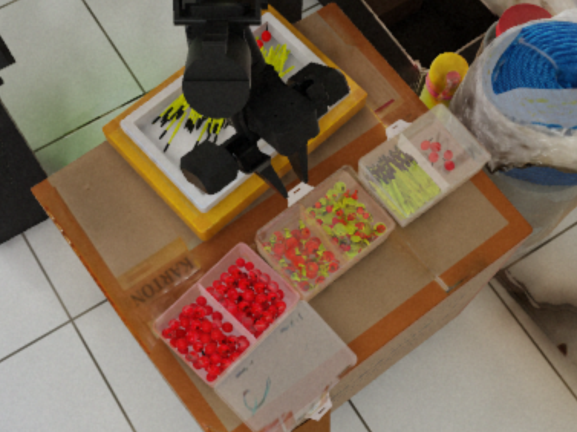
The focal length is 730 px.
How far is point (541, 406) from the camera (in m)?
1.138
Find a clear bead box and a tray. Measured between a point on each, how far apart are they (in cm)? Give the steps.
Clear bead box: at (273, 403), depth ~ 77.2 cm
Tray: at (162, 178), depth ~ 83.8 cm
Difference in the image plane ~ 27.7 cm
Depth difference = 83.8 - 77.2 = 6.6 cm
Total distance = sqrt(difference in the image plane**2 + depth difference**2) = sqrt(27.7**2 + 6.6**2) = 28.5 cm
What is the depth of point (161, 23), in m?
1.352
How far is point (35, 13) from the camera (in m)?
1.354
